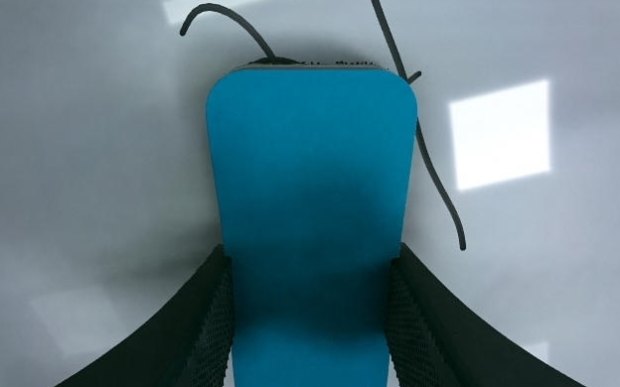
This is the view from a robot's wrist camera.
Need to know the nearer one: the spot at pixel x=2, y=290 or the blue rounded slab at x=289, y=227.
Closer: the blue rounded slab at x=289, y=227
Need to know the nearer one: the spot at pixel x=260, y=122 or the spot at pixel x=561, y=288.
Closer: the spot at pixel x=260, y=122
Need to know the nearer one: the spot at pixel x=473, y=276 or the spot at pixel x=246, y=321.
Closer: the spot at pixel x=246, y=321
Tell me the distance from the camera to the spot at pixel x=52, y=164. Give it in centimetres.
I'd estimate 11.8 cm.
